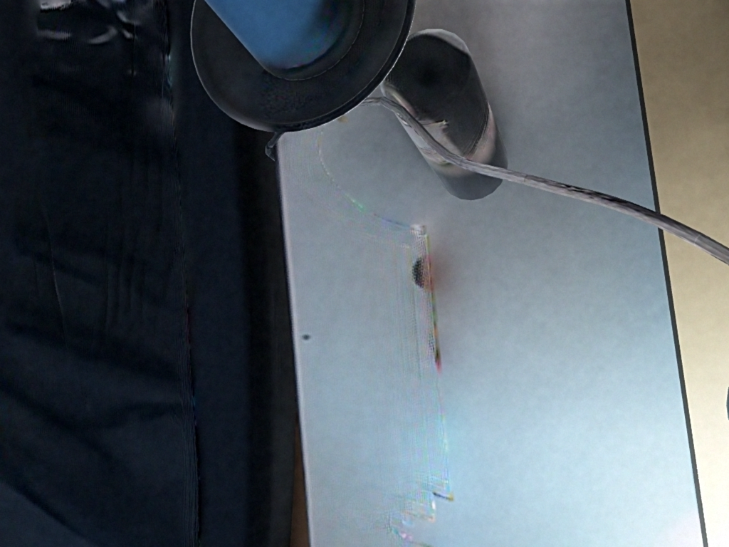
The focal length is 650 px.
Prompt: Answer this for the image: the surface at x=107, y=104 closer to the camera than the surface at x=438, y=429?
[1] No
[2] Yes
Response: [1]

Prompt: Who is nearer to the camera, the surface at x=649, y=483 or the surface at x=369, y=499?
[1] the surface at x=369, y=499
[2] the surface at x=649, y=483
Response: [2]

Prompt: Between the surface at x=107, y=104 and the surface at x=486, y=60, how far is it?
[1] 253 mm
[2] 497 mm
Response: [2]

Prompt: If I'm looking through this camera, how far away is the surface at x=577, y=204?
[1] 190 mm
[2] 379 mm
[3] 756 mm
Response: [2]

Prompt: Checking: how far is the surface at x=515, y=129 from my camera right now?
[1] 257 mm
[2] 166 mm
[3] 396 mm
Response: [3]

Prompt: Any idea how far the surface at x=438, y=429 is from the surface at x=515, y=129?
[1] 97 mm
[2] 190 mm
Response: [2]

